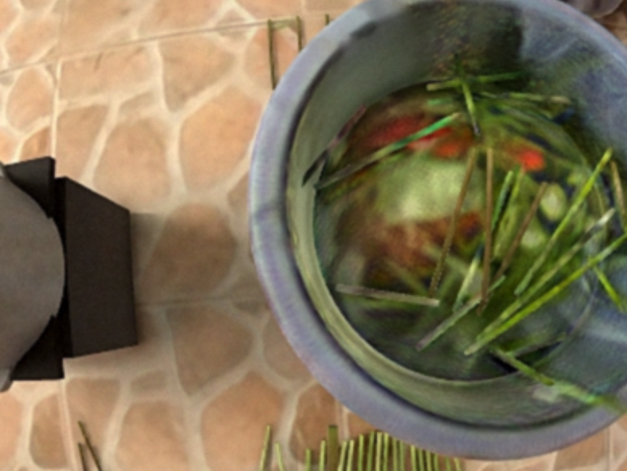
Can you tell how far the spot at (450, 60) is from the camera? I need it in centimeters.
Approx. 30.5cm.
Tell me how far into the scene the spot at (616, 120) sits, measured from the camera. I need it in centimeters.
Approx. 27.1cm.
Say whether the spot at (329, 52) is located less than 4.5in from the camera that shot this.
No.
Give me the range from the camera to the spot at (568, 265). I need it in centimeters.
Approx. 28.6cm.
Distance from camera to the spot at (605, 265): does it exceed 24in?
No.
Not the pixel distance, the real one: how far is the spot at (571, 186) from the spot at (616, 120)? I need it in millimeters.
Approx. 53mm.
